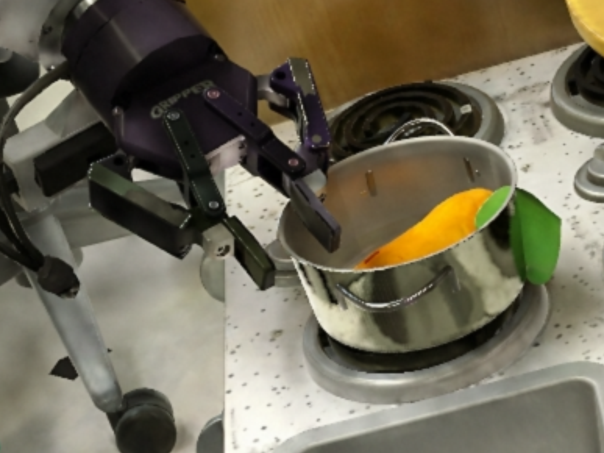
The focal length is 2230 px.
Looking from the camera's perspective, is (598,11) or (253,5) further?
(253,5)

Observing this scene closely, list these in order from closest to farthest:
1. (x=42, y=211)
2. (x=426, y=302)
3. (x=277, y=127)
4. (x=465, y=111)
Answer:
(x=426, y=302) < (x=465, y=111) < (x=277, y=127) < (x=42, y=211)

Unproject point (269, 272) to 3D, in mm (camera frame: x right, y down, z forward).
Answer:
(-16, 23, 1117)

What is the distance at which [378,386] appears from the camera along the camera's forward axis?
1.15 m

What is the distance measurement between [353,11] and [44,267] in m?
0.33

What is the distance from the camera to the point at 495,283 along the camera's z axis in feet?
3.73

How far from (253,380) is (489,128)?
24.3 cm

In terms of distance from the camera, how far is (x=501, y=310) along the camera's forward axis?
3.764ft

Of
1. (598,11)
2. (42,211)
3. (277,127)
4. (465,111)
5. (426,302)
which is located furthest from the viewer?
(42,211)

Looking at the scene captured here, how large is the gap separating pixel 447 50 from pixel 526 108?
8.2 cm

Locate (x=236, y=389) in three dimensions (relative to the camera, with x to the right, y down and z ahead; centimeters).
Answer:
(-3.5, 8.8, 120.5)

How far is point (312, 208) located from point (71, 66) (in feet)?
0.51

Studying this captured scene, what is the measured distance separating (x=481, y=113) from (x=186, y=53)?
0.27m

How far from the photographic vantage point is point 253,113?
45.95 inches

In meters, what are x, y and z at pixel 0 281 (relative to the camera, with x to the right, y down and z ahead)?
(-0.320, 0.059, 2.390)

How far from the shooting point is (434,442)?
1136mm

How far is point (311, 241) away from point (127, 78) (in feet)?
0.45

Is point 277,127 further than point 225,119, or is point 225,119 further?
point 277,127

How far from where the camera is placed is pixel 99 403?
2159 mm

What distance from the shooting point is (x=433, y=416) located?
113.0 cm

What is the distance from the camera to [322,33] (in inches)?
56.08

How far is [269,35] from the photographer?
1.42 metres

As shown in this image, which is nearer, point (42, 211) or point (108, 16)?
point (108, 16)
